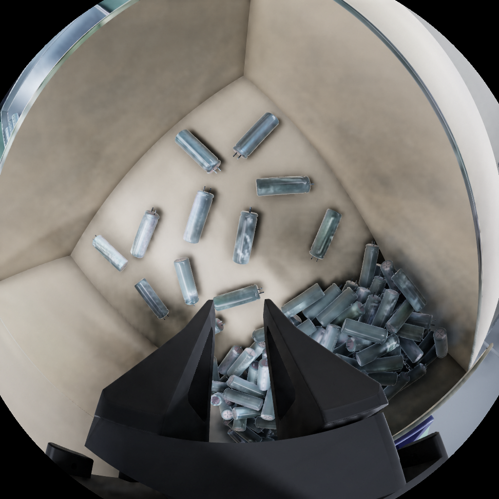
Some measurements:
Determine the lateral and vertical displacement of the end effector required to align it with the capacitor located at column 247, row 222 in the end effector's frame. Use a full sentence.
The gripper is lined up with the capacitor located at column 247, row 222 once it moves 0.8cm to the right and 2.7cm up.

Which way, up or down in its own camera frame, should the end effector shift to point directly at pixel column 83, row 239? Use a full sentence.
In my own camera frame, to point at pixel column 83, row 239 I have to go up.

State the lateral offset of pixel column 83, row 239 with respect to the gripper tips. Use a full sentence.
I need to move sideways to line up with pixel column 83, row 239, and the move is 16.7cm to the left.

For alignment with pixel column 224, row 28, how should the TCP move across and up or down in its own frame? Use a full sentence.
To point right at pixel column 224, row 28, I need to shift 0.6cm to the left and 15.7cm up.

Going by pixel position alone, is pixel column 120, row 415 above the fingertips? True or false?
False.

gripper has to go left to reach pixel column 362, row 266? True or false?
false

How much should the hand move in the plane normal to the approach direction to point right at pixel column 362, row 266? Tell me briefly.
Move 11.6cm to the right and 1.4cm down.

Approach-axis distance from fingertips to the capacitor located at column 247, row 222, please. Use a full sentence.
In the gripper's forward direction, the gap from the tips to the capacitor located at column 247, row 222 measures 5.9cm.

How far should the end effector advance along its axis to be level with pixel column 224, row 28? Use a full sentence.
Counting only the direction the gripper points, pixel column 224, row 28 is ahead of the jaw tips by 3.0cm.

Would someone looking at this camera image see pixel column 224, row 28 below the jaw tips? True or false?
False.

